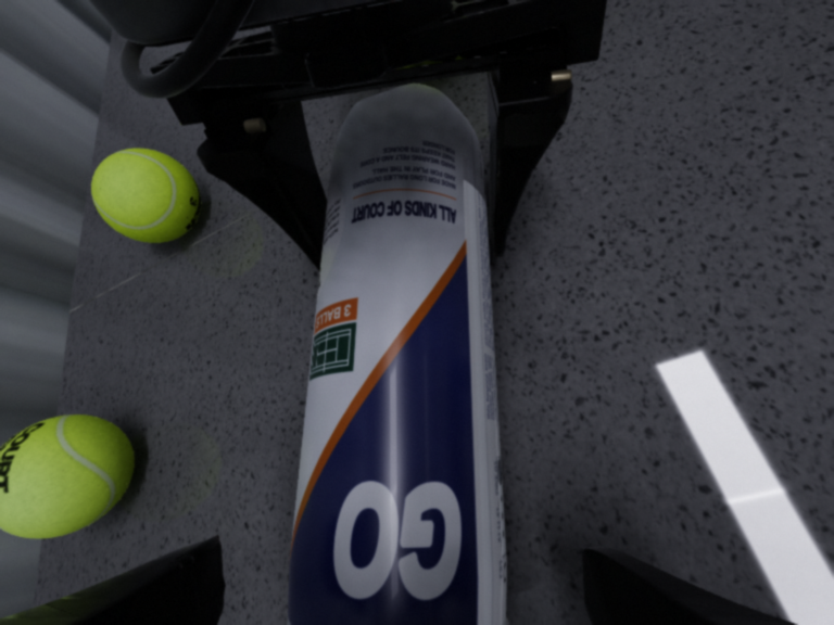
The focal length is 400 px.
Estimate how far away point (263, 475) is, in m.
0.220
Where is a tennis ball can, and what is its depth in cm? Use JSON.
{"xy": [375, 453], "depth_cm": 11.8}
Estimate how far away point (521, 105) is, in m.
0.117
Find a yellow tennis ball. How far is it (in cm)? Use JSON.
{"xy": [37, 496], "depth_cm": 20.4}
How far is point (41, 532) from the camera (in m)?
0.211
